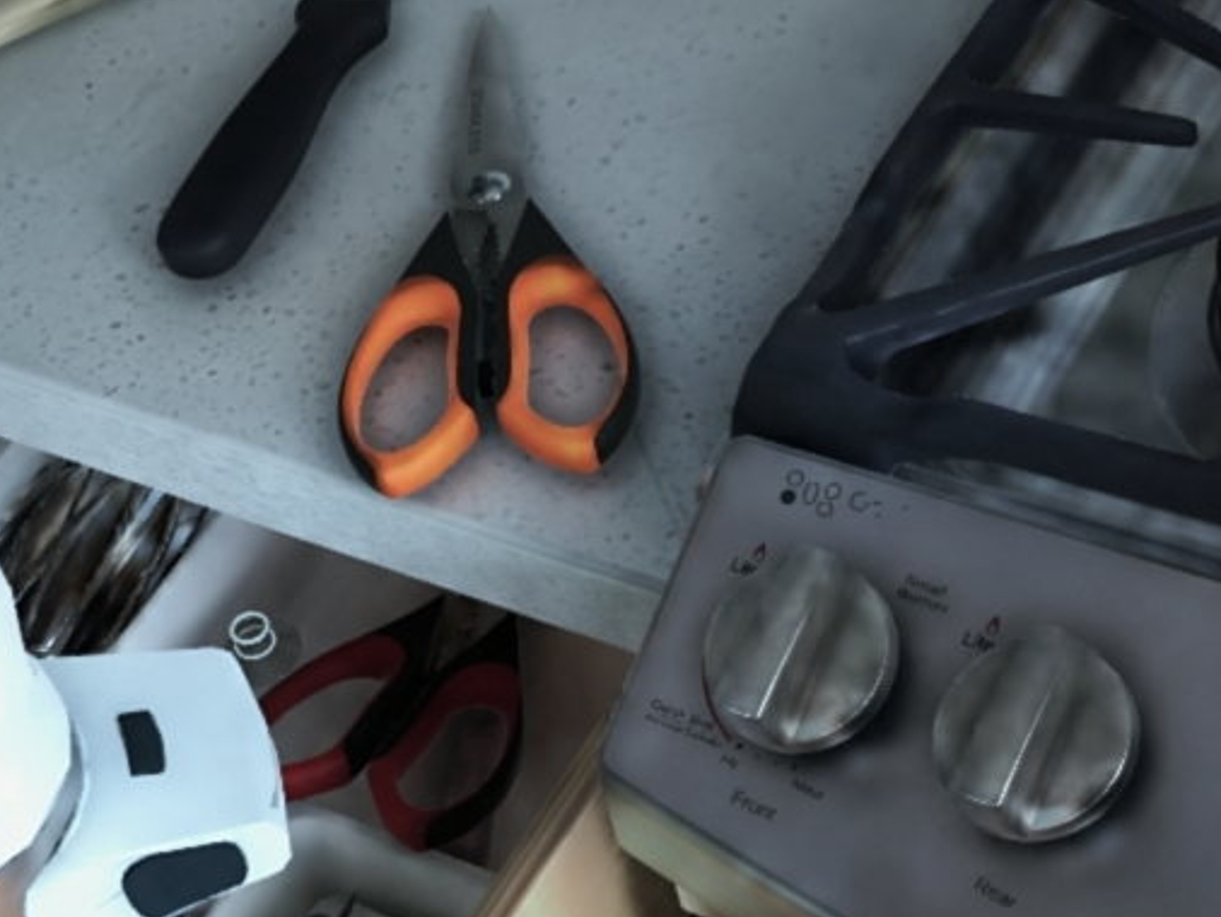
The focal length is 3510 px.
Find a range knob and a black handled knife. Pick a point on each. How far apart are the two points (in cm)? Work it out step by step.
Range knob: at (1017, 739), depth ≈ 88.0 cm
Black handled knife: at (295, 85), depth ≈ 114.9 cm
Gap across the image ≈ 27.1 cm
Depth gap = 114.9 - 88.0 = 26.9 cm
Total distance = √(gap across the image² + depth gap²) = √(27.1² + 26.9²) = 38.2 cm
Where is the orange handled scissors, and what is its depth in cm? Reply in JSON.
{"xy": [486, 177], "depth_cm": 111.1}
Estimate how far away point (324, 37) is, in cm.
116.4
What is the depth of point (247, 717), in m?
0.887
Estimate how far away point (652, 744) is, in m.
0.960
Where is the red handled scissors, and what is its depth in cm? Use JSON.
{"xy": [474, 676], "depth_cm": 113.6}
